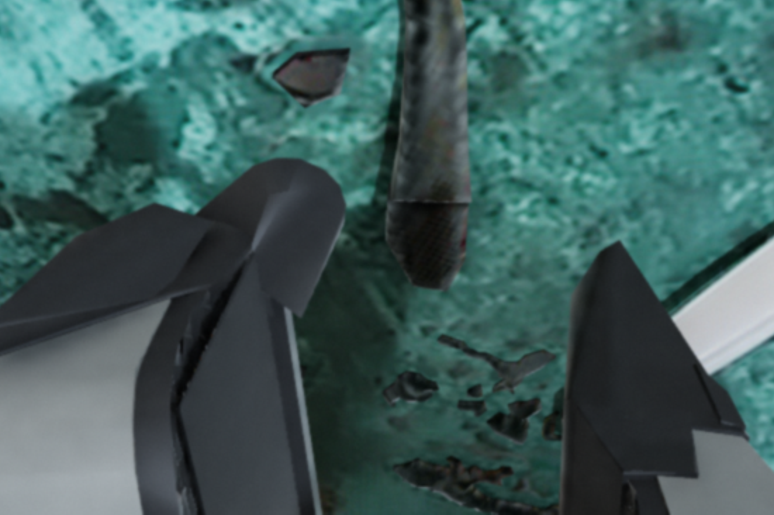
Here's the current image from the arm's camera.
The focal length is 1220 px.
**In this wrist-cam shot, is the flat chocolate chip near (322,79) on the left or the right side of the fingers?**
Left.

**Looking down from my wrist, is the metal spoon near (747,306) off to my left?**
No.

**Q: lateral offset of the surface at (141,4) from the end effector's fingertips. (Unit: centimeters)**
Left 3.7 centimeters.

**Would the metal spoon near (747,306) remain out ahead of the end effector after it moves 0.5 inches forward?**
Yes.

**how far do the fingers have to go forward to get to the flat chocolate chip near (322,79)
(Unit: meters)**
About 0.033 meters.

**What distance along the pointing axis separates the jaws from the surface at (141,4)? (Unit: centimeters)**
About 3.5 centimeters.

